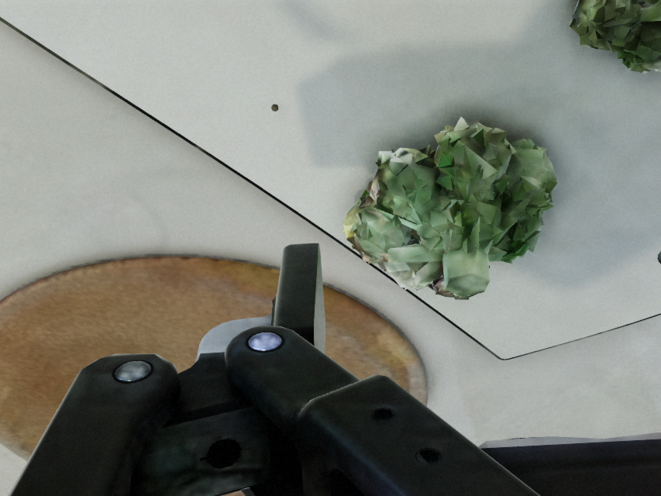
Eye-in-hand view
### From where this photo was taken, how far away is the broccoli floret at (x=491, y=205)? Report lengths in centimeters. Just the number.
21

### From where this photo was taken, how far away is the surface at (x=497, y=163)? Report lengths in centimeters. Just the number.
20

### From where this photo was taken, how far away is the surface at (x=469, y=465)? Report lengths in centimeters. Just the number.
8

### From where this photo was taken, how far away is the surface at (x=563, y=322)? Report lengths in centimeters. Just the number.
29

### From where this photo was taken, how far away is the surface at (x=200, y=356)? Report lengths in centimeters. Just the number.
13

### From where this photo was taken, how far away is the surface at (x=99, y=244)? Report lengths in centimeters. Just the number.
27

